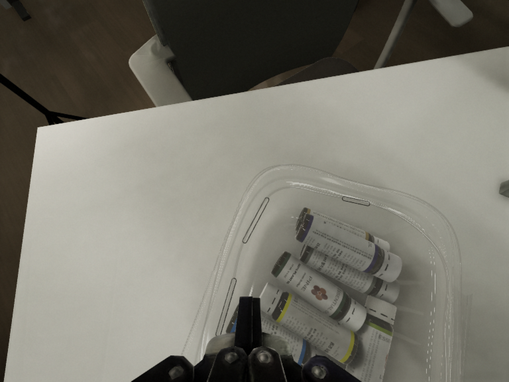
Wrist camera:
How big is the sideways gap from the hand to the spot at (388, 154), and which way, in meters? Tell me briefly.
Measured left/right from the fingertips, the spot at (388, 154) sits 0.146 m right.
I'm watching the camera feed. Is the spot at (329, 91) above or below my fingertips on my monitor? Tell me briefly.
The spot at (329, 91) appears above the fingertips in the frame.
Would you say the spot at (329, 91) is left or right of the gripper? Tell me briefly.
With respect to the fingers, the spot at (329, 91) is located on the right.
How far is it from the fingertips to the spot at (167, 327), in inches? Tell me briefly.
The spot at (167, 327) lies roughly 4.4 in from the fingertips.
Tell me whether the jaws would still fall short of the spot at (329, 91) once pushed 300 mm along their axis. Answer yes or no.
No
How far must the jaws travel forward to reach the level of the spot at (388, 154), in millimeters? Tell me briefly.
The approach-axis offset between the TCP and the spot at (388, 154) is 129 mm.
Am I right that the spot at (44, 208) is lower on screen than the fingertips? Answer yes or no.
No.
